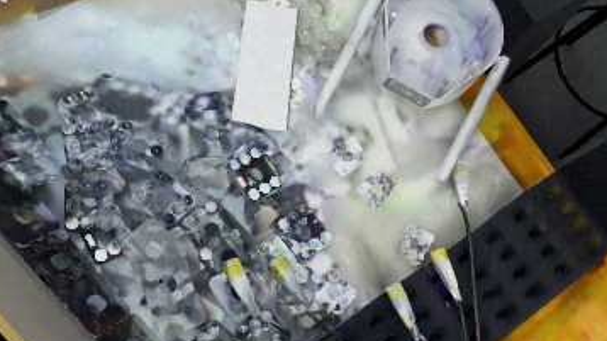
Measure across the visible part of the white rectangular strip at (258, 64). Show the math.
Actual size ≈ 5.2 cm
Opposite edges: (239, 62), (292, 68)
Size in pixels = √((292 - 239)² + (68 - 62)²) = 53 px
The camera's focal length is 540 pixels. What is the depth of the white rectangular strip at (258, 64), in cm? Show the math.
Distance from the camera = focal length · actual size / size in pixels = 540 · 5.2 / 53 = 53.0 cm
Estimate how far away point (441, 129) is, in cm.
56.6
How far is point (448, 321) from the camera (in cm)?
49.3
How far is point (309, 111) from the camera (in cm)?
53.8
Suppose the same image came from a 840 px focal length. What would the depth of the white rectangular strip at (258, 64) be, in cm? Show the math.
Distance from the camera = focal length · actual size / size in pixels = 840 · 5.2 / 53 = 82.4 cm
